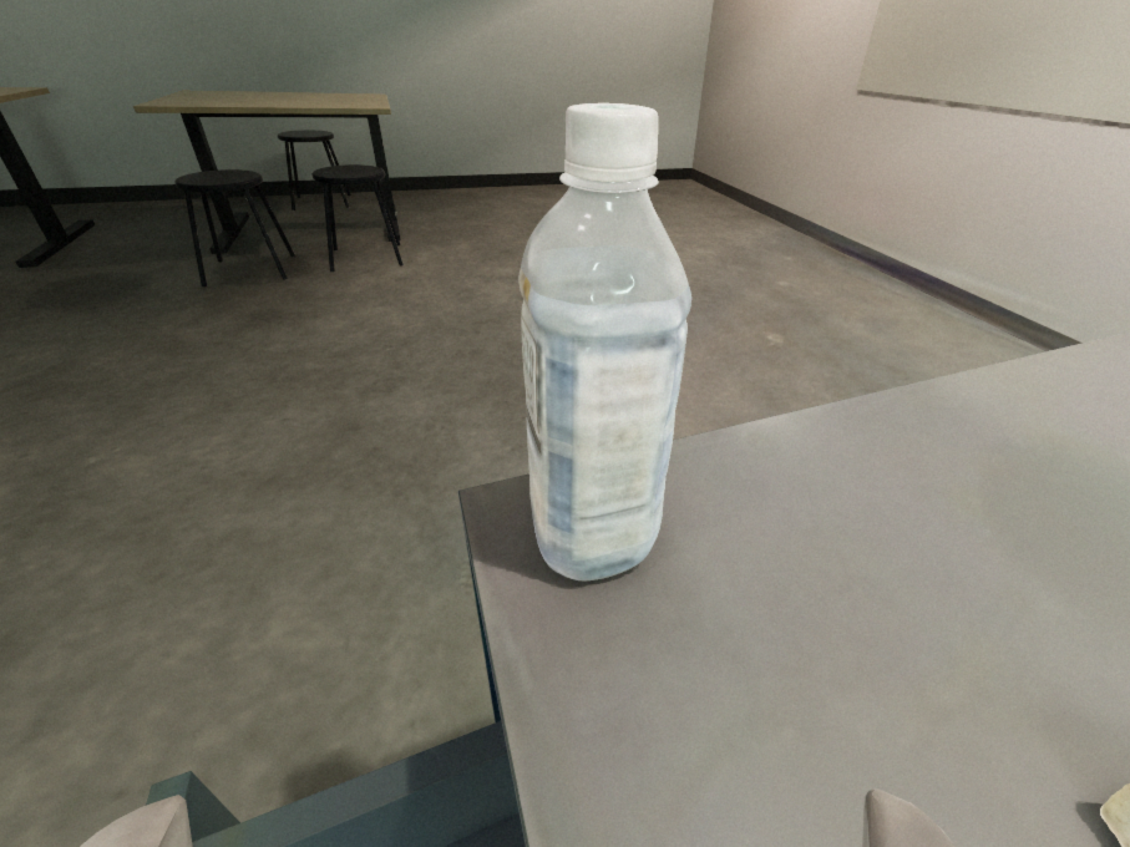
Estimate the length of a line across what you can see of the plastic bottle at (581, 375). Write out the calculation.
Physical size ≈ 6.1 cm
Edge pixels: (524, 379), (682, 370)
Apparent size = √((682 - 524)² + (379 - 370)²) = 158 px
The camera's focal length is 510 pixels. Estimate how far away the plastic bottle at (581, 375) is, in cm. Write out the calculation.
Distance = focal length · physical size / apparent size = 510 · 6.1 / 158 = 19.7 cm
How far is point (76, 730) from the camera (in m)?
0.907
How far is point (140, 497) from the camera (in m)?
1.352
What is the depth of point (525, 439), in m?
1.626
